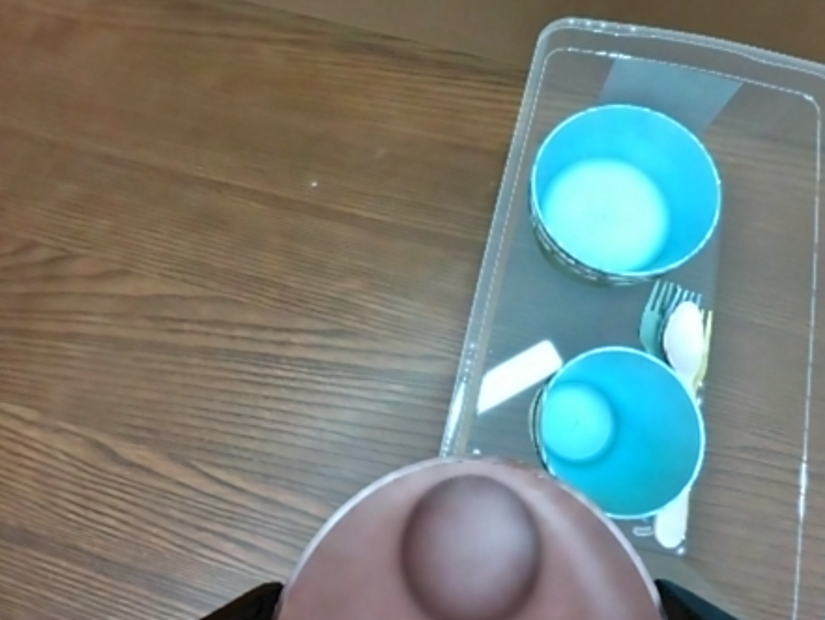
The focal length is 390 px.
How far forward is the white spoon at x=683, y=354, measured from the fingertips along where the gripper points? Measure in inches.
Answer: 7.6
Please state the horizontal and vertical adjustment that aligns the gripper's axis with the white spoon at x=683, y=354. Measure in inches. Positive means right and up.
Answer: +5.8, +0.8
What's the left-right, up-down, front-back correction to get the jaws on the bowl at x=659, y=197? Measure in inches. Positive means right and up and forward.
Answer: +5.5, +5.2, +8.7
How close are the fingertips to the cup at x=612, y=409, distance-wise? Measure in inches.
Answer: 7.9
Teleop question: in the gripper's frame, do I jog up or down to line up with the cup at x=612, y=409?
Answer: down
